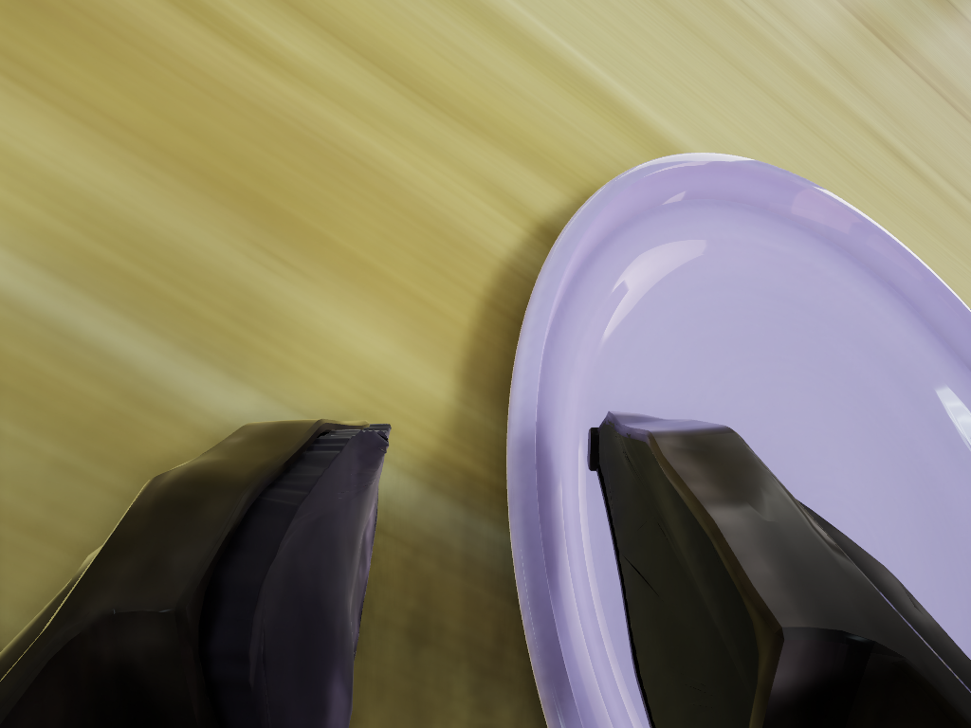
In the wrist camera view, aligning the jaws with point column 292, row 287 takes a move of 1.4 inches to the left and 0.6 inches up.
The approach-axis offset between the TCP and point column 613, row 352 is 1.8 inches.
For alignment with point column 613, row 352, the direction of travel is right.
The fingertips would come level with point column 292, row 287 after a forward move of 1.0 inches.
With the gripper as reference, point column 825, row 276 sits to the right.
